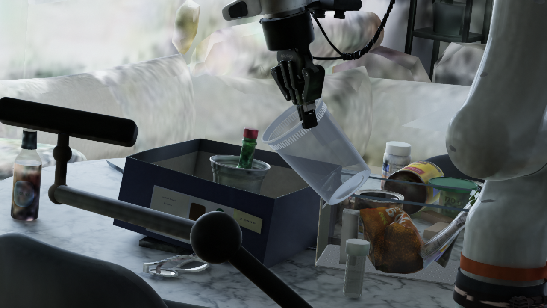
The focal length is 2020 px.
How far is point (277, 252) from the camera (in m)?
3.188
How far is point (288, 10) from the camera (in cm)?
297.3
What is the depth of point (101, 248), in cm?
319.7
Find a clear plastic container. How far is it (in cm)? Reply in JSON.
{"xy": [309, 152], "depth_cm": 304.8}
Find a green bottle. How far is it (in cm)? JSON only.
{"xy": [249, 148], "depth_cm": 329.3}
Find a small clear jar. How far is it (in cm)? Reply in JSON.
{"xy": [356, 264], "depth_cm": 304.3}
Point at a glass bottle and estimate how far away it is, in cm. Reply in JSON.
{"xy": [26, 191], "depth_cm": 330.0}
